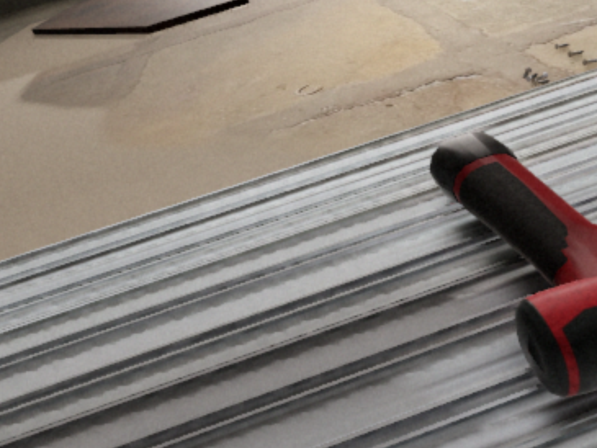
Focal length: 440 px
distance from camera to the surface at [440, 241]?
The camera is 29.1 cm from the surface at [440, 241].
distance from camera to the surface at [241, 265]?
The camera is 33.4 cm from the surface at [241, 265].
distance from camera to the surface at [578, 84]?
The camera is 37.7 cm from the surface at [578, 84].
